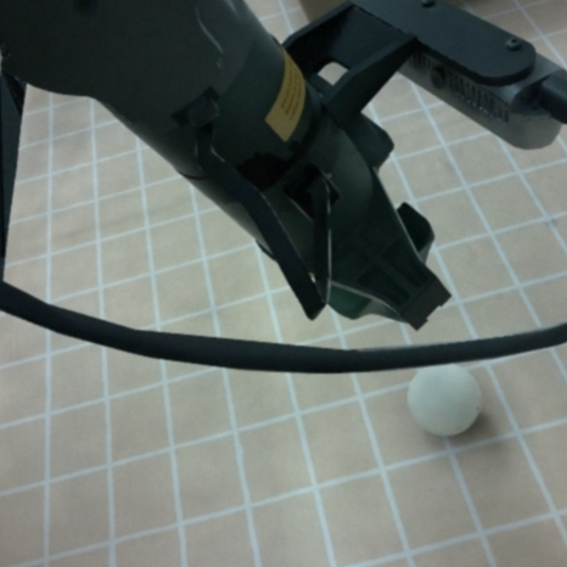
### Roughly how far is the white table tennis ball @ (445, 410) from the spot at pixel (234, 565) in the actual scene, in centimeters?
14.1

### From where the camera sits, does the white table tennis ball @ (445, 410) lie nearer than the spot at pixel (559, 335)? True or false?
False.

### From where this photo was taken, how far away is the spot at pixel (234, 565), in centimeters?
39.7

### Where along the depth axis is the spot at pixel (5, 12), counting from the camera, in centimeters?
18.2

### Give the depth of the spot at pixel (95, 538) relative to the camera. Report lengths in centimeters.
42.1

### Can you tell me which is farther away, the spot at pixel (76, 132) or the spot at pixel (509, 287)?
spot at pixel (76, 132)

